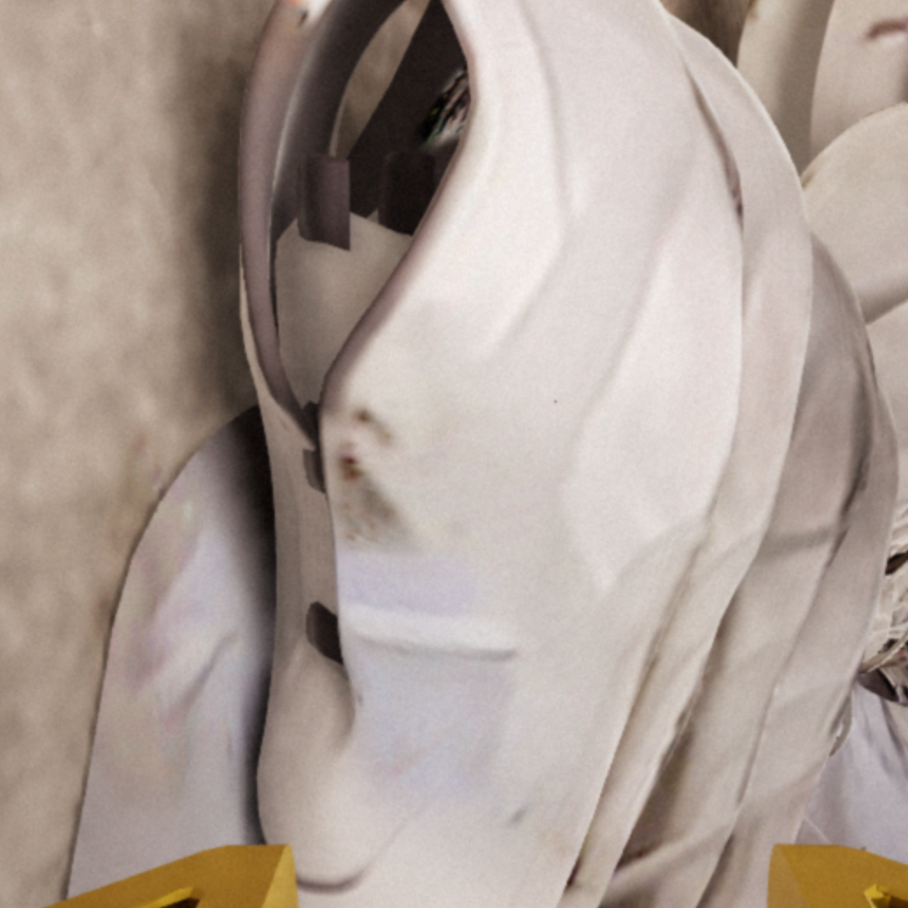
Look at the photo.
To line the gripper up with the spot at [548, 39], it should move 0.7 centimeters right and 1.7 centimeters up.
The Euclidean distance from the gripper fingertips to the spot at [483, 387] is 16.6 centimeters.
Ignoring sideways offset, the spot at [548, 39] is ahead of the fingertips along the approach axis by 18.3 centimeters.
